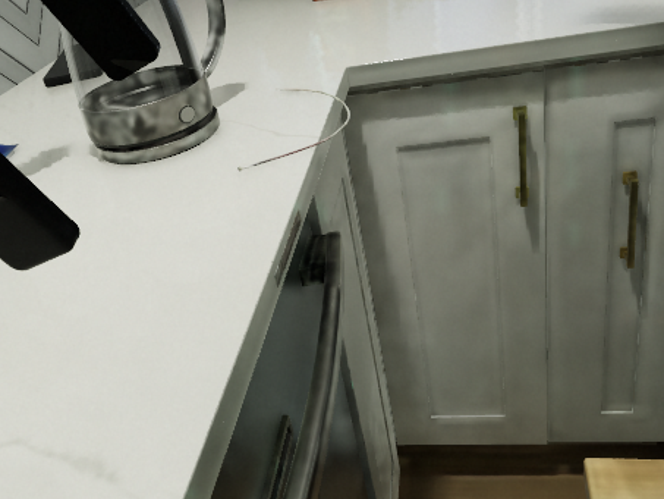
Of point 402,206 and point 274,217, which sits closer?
point 274,217

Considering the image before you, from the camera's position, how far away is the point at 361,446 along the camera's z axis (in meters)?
0.96

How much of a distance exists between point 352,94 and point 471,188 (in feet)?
0.77

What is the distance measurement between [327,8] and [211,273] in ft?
2.89

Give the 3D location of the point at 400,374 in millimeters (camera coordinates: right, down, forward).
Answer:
(127, 234, 1258)

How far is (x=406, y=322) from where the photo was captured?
118.8cm

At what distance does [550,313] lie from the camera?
1.14 m

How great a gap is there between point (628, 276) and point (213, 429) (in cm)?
88.7

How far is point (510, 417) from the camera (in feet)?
4.21

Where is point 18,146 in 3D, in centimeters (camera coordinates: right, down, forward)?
(-43.0, -14.2, 88.7)

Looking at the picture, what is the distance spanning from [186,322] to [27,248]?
1.066ft

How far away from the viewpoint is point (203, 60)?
85.2 centimetres

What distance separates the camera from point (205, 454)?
1.240 ft

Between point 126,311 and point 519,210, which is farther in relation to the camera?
point 519,210

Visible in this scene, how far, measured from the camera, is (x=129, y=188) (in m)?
0.70

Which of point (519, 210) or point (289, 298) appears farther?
point (519, 210)

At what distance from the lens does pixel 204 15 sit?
55.91 inches

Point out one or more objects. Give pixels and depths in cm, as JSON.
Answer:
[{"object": "cabinet door", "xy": [463, 300], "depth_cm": 115.2}]
